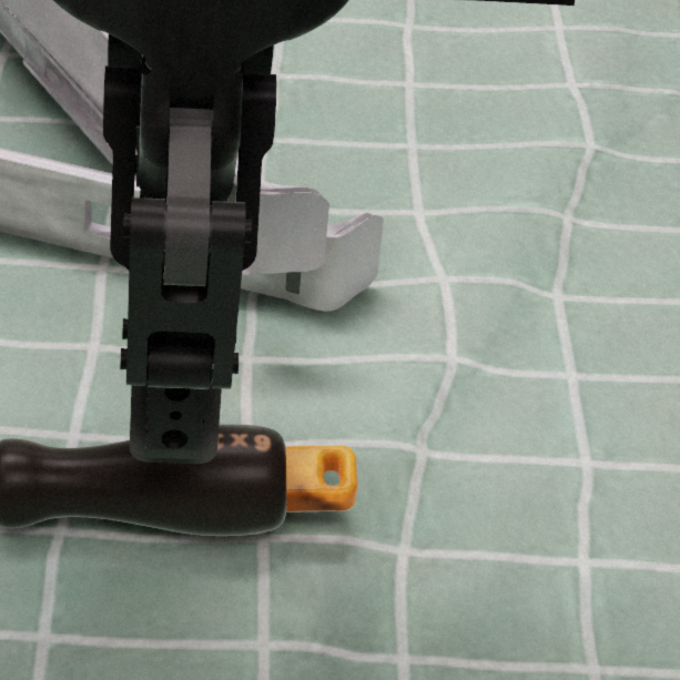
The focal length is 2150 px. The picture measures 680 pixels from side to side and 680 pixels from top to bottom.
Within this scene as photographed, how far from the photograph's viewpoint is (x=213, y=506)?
22.51 inches

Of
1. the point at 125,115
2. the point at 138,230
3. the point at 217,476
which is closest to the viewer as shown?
the point at 138,230

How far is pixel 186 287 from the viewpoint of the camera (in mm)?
469

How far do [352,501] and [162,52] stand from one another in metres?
0.170

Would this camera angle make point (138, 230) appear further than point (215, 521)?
No

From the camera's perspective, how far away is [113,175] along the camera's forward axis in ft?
1.612

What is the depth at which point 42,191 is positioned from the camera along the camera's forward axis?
67.2 centimetres

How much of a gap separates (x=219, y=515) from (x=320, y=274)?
0.112m

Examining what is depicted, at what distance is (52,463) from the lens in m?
0.576

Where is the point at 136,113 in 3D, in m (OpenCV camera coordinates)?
(-0.046, -0.051, 0.486)

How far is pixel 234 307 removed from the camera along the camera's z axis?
468mm

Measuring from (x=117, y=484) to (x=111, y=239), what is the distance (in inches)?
3.90

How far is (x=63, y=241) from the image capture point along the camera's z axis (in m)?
0.682

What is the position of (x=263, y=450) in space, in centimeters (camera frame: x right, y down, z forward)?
(-2.0, 3.0, 57.4)

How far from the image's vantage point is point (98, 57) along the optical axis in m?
0.684

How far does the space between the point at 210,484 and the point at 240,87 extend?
14.1 cm

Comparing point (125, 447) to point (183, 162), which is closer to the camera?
point (183, 162)

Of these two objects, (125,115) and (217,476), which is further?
(217,476)

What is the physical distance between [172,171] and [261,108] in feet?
0.125

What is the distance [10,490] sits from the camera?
571mm

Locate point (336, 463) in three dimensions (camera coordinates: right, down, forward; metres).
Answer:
(-0.001, 0.034, 0.589)

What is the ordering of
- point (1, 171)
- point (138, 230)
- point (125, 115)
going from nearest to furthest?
point (138, 230) → point (125, 115) → point (1, 171)

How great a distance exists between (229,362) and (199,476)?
9.3cm
